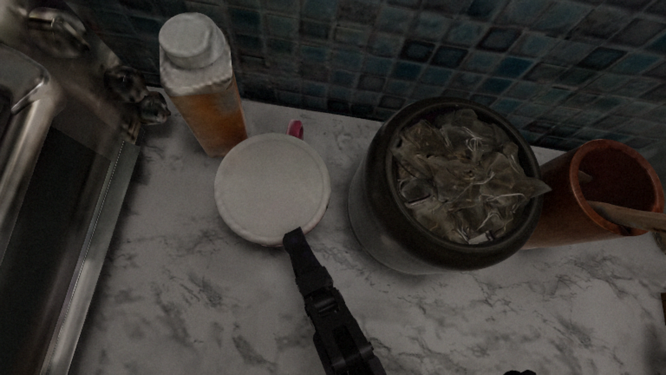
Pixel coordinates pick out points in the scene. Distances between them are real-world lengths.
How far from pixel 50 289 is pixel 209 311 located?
0.14 meters

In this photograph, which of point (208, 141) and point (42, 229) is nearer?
point (42, 229)

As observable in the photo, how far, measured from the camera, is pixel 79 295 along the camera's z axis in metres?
0.31

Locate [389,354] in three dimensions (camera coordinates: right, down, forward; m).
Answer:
(0.064, 0.189, 0.380)

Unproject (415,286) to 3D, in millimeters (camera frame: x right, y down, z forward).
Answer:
(100, 119, 405)

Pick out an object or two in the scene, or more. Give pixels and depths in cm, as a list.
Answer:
- white round lid (297, 177): 33.5 cm
- tea bag (508, 180): 28.7 cm
- dark round pot (393, 229): 28.2 cm
- tea bags (452, 190): 27.9 cm

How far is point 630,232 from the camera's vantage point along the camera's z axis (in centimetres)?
29.0

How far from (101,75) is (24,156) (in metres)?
0.14

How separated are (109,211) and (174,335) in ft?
0.48

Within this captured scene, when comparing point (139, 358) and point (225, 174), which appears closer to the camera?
point (225, 174)

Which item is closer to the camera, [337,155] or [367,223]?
[367,223]

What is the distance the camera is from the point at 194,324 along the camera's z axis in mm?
367

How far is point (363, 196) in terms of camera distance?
0.31 m

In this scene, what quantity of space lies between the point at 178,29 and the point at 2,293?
0.765 ft

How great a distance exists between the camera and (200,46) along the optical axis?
0.858 ft

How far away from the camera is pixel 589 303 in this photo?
42.4 cm

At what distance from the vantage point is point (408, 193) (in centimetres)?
28.1

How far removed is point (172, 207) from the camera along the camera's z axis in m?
0.40
